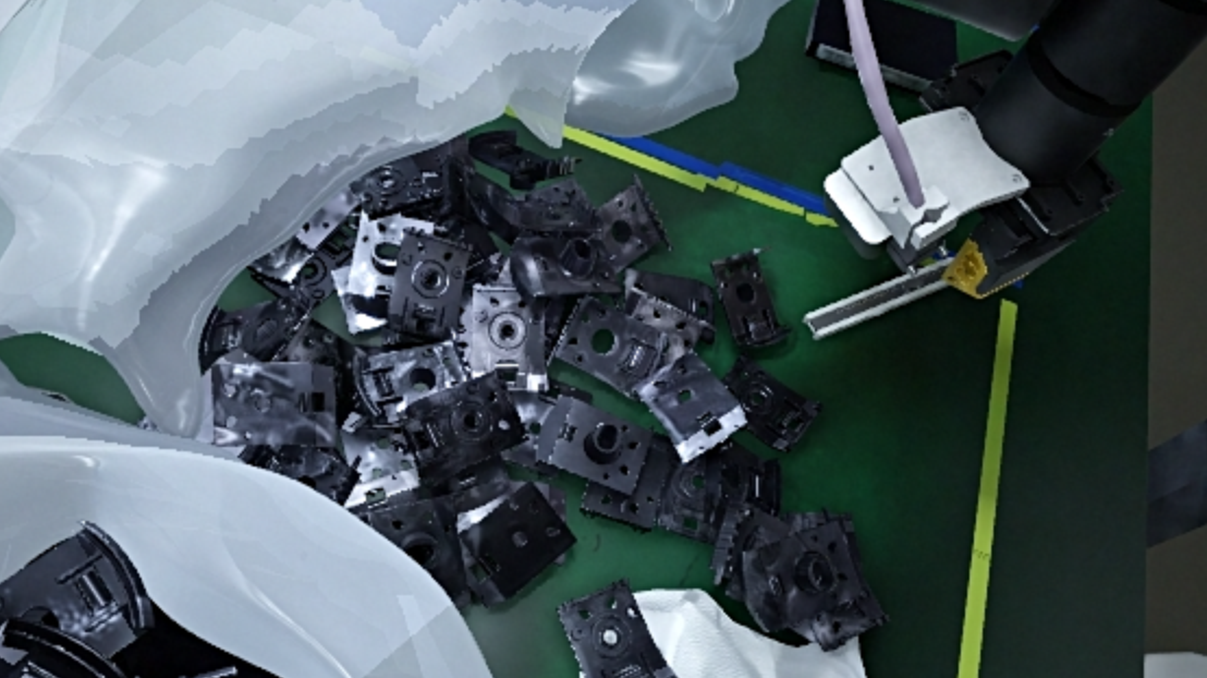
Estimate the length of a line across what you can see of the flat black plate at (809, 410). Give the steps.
Actual size ≈ 5.2 cm
Edge pixels: (725, 377), (805, 432)
Apparent size = √((805 − 725)² + (432 − 377)²) = 97 px
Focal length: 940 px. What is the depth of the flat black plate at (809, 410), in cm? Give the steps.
Distance from the camera = focal length × actual size / apparent size = 940 × 5.2 / 97 = 50.4 cm
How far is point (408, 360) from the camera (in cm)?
45.3
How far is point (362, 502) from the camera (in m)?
0.428
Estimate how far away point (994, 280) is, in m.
0.477
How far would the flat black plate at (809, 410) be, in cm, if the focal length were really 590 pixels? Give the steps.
Distance from the camera = focal length × actual size / apparent size = 590 × 5.2 / 97 = 31.6 cm
